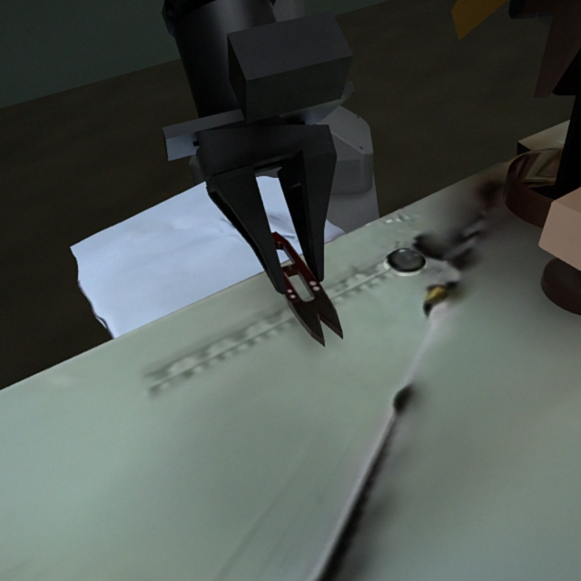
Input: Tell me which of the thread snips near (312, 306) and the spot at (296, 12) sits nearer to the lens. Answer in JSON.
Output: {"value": "thread snips near (312, 306)"}
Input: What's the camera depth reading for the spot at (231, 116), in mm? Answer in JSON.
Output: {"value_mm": 241}
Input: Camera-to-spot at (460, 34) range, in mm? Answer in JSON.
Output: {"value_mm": 200}
